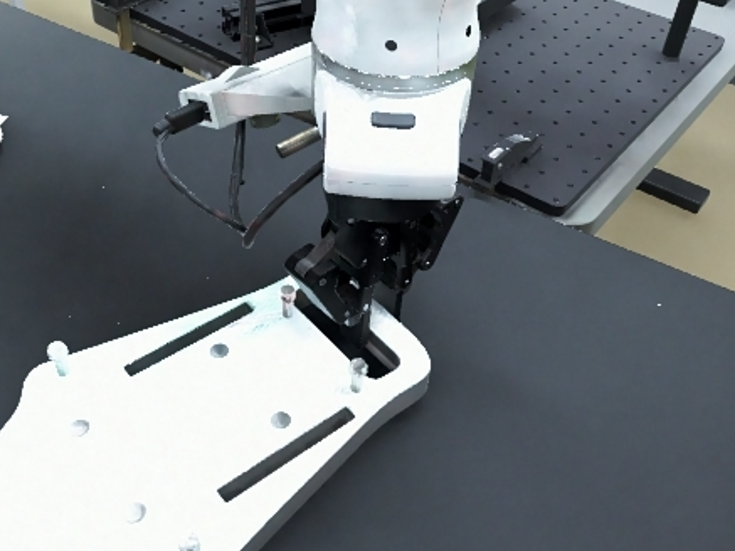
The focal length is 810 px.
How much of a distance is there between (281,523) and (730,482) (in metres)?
0.286

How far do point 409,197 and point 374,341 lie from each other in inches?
7.60

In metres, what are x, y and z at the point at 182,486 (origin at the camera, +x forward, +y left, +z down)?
(0.466, 0.105, 0.120)

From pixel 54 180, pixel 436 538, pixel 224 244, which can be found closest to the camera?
pixel 436 538

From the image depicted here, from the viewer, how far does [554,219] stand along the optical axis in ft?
2.409

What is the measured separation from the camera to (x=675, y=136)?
885 mm

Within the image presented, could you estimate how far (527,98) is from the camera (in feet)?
2.841

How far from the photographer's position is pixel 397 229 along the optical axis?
51.0cm

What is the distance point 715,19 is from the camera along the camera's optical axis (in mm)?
1088

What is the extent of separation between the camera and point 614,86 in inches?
35.48

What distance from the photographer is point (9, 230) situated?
0.651 metres

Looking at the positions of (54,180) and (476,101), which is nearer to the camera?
(54,180)

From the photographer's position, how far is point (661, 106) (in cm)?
87.8

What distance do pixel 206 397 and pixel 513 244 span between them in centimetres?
30.3

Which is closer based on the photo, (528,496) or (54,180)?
(528,496)

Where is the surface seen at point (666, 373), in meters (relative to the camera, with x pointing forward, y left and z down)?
(0.594, -0.215, 0.070)

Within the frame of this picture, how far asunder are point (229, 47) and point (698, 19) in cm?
63.3

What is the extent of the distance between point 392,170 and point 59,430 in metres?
0.266

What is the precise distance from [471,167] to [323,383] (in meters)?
0.320

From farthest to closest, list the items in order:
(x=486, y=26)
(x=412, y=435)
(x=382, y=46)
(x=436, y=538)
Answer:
(x=486, y=26) > (x=412, y=435) > (x=436, y=538) > (x=382, y=46)

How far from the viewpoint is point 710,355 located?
0.611 meters

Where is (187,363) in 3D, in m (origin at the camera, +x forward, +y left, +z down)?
(0.529, 0.117, 0.057)

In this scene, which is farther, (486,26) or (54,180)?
(486,26)
